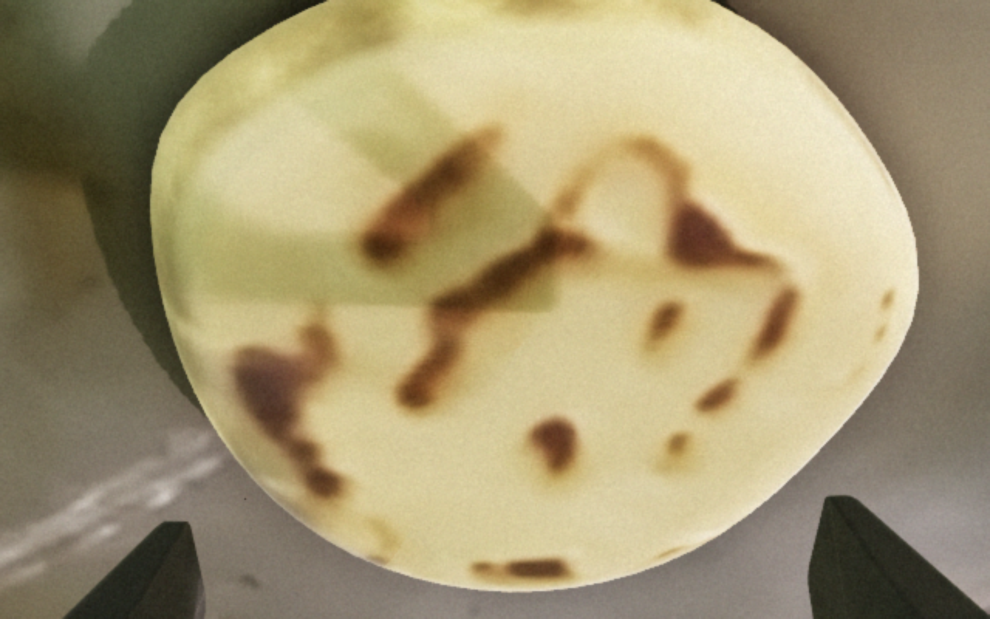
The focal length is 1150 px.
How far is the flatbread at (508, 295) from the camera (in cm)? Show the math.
Real size: about 10.4 cm
Edges: (160, 295), (917, 295)
Size in the image = 917 - 160 = 757 px
Distance from the camera = focal length * real size / size in the image = 1150 * 10.4 / 757 = 15.8 cm
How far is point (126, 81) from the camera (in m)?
0.158
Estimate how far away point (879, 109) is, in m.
0.160
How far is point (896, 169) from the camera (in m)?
0.166
